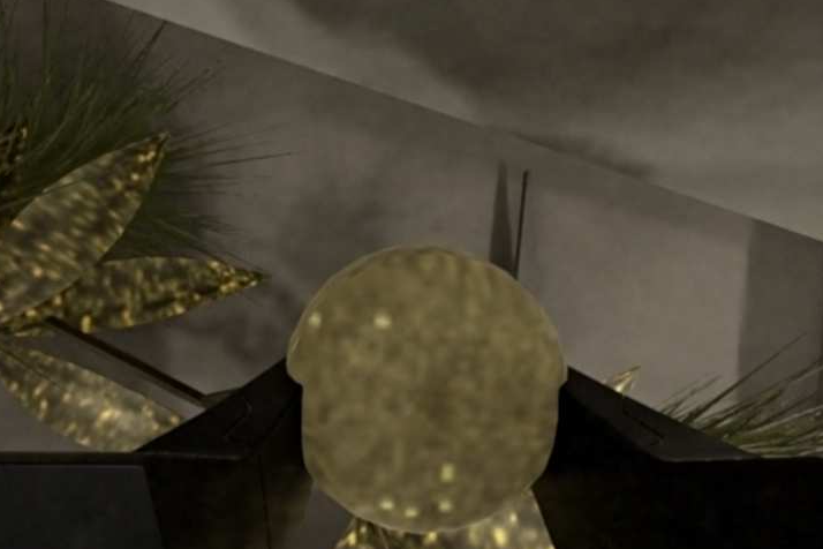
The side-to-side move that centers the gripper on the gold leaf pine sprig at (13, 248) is 11.1 cm to the left.
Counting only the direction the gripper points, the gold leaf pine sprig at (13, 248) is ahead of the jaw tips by 2.7 cm.
